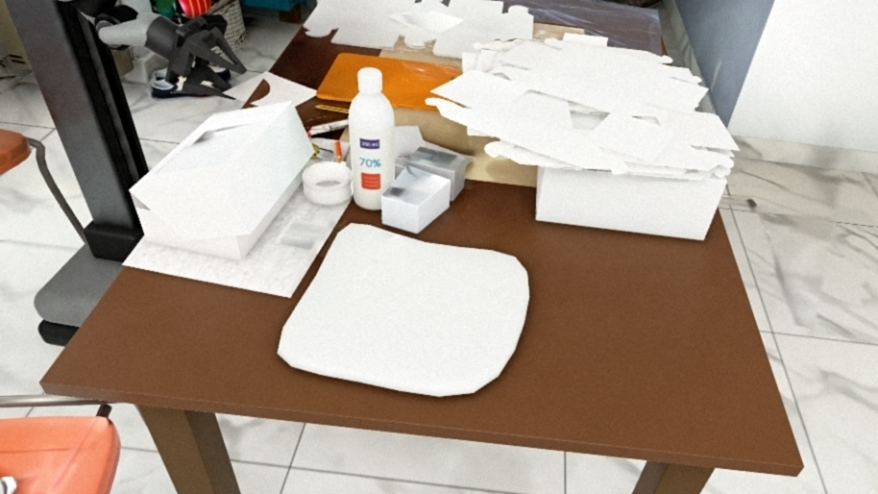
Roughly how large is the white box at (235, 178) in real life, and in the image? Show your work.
Physical size: about 21.8 cm
Edges: (163, 244), (300, 120)
Size in the image = sqrt((300 - 163)^2 + (244 - 120)^2) = 185 px
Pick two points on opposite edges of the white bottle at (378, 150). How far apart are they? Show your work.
Physical size: about 5.3 cm
Edges: (350, 152), (394, 150)
Size in the image = sqrt((394 - 350)^2 + (152 - 150)^2) = 44 px
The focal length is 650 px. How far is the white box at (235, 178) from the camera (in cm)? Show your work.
Depth = focal length * physical size / size in the image = 650 * 21.8 / 185 = 76.6 cm
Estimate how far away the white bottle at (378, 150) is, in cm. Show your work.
Depth = focal length * physical size / size in the image = 650 * 5.3 / 44 = 78.3 cm
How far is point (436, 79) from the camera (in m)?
1.128
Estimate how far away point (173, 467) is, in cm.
75.8
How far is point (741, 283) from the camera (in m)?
0.805
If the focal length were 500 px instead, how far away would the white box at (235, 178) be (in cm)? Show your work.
Depth = focal length * physical size / size in the image = 500 * 21.8 / 185 = 58.9 cm
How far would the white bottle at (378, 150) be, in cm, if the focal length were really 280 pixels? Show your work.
Depth = focal length * physical size / size in the image = 280 * 5.3 / 44 = 33.7 cm
